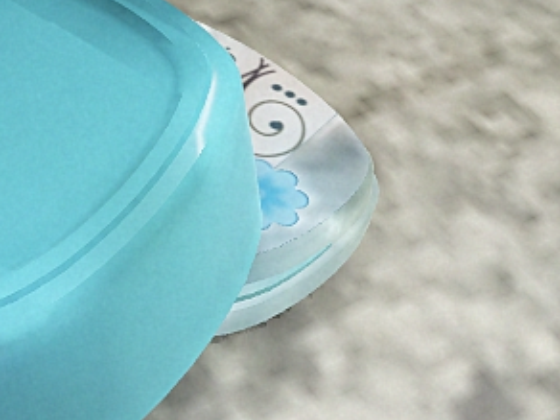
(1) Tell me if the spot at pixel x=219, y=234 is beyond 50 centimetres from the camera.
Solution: no
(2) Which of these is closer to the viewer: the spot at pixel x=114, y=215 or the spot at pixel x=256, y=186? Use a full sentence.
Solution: Looking at the spot at pixel x=114, y=215 and the spot at pixel x=256, y=186, what sits nearer the lens is the spot at pixel x=114, y=215.
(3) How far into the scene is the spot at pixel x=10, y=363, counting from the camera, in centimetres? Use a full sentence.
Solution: From the viewpoint of this photo, the spot at pixel x=10, y=363 is 29.8 centimetres away.
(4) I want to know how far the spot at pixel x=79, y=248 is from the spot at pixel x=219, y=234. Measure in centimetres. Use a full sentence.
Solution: Taking depth into account, the spot at pixel x=79, y=248 and the spot at pixel x=219, y=234 are 5.7 centimetres apart.
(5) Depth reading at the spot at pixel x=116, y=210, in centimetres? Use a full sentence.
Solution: From the viewpoint of this photo, the spot at pixel x=116, y=210 is 30.7 centimetres away.
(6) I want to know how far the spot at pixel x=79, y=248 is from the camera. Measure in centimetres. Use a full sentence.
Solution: The distance between the lens and the spot at pixel x=79, y=248 is 30.0 centimetres.
